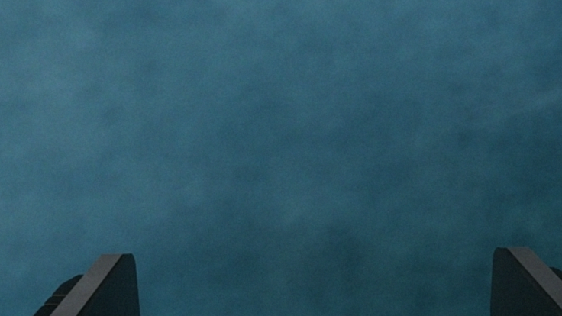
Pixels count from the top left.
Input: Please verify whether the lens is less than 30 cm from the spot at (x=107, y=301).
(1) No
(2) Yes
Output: (2)
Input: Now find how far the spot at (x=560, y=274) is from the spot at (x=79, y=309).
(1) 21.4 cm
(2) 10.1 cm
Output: (2)
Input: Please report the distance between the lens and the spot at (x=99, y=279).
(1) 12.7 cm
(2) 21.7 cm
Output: (1)
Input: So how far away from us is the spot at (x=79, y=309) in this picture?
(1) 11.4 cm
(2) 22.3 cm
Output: (1)
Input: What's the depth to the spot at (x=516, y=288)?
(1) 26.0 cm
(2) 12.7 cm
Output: (2)
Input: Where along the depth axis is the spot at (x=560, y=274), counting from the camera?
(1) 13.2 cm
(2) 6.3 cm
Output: (1)
